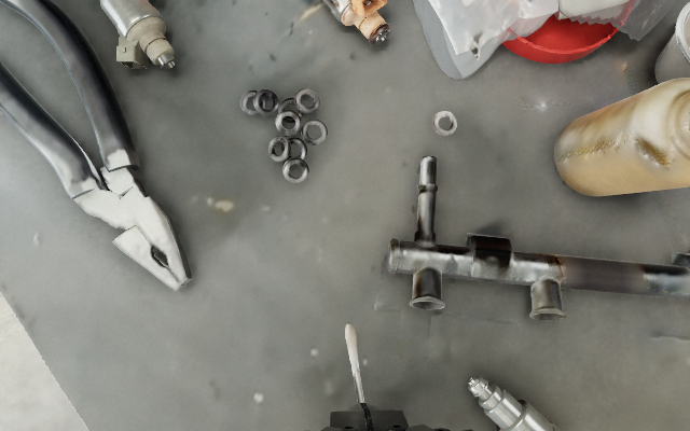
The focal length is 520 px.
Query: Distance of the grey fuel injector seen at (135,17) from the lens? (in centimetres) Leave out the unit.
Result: 27.1
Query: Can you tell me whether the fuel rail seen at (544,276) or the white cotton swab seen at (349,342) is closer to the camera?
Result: white cotton swab
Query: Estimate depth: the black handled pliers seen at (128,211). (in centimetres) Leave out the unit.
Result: 27.4
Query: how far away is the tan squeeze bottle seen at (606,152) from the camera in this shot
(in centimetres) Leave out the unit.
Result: 24.2
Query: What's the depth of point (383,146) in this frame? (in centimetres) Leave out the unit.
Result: 29.6
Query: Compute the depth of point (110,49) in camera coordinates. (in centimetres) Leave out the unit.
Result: 29.5
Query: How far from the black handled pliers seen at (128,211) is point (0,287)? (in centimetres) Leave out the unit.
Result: 8.5
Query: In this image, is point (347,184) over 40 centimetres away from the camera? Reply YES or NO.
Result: NO
